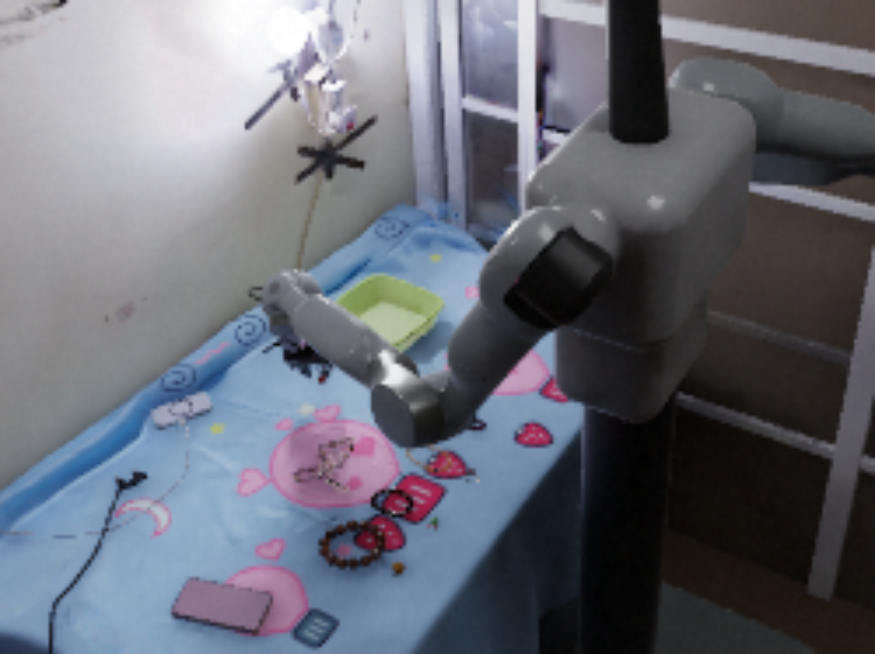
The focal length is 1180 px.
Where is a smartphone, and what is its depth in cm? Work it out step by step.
Position in the image: (246, 606)
Endpoints: (178, 597), (268, 615)
Size in pixels = √((268 − 178)² + (615 − 597)²) = 92 px
Actual size ≈ 14.1 cm
Distance = focal length × actual size / size in pixels = 1180 × 14.1 / 92 = 180.8 cm
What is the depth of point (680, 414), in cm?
250.6
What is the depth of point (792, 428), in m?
2.35
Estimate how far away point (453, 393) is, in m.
1.53
